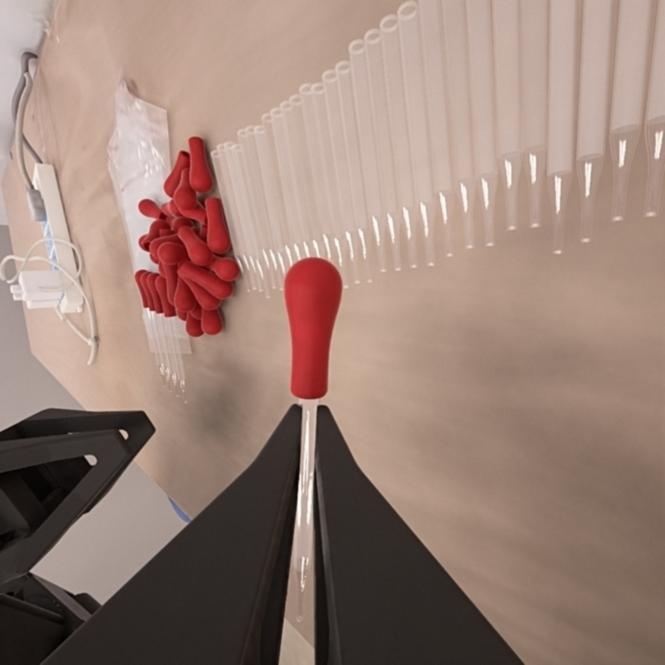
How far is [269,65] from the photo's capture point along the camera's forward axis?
0.199 meters

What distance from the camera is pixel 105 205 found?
1.436 ft

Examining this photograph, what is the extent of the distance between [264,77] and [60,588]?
55.4 cm

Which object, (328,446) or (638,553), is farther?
(638,553)

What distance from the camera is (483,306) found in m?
0.136

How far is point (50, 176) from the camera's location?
0.591 m

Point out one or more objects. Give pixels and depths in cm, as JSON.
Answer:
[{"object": "glass dropper tube", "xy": [630, 45], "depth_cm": 9.2}, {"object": "loose red bulb", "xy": [217, 241], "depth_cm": 24.0}, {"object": "clear tube", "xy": [451, 28], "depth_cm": 12.2}]

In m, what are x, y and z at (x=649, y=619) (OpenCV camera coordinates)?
(0.100, 0.091, 0.114)

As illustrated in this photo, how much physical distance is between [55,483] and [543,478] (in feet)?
0.858

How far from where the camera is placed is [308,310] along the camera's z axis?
0.089 m

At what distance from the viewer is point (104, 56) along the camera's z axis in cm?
36.9

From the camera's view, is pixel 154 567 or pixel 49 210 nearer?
pixel 154 567

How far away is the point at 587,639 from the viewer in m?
0.127

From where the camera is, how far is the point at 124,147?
360mm

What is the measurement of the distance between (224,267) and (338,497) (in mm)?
203

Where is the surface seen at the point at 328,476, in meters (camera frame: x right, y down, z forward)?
(-0.001, 0.027, 0.068)

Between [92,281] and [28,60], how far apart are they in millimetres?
360

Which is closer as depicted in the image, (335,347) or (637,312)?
(637,312)
